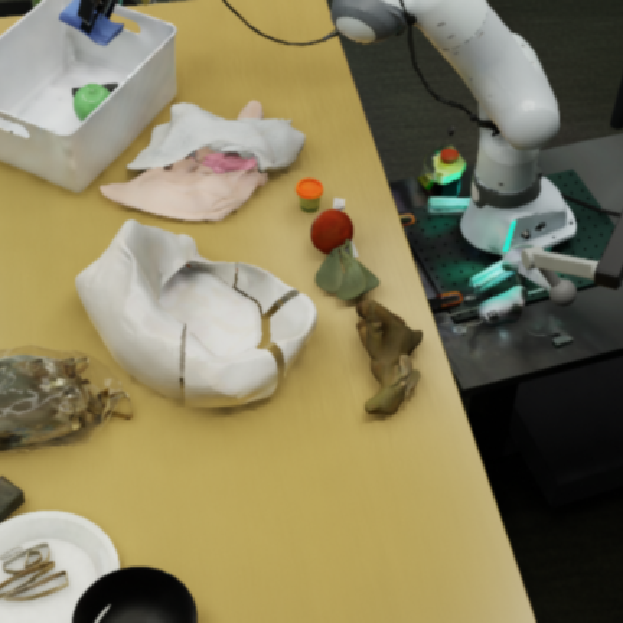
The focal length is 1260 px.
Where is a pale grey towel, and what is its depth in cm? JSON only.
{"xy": [276, 152], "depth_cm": 241.0}
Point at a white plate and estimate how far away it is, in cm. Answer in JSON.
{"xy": [93, 548], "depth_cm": 186.6}
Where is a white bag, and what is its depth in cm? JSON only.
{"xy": [162, 345], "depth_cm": 200.0}
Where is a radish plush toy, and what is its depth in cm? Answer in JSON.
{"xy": [323, 230], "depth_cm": 225.0}
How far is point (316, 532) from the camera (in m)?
1.915
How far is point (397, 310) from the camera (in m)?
2.225
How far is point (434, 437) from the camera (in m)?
2.044
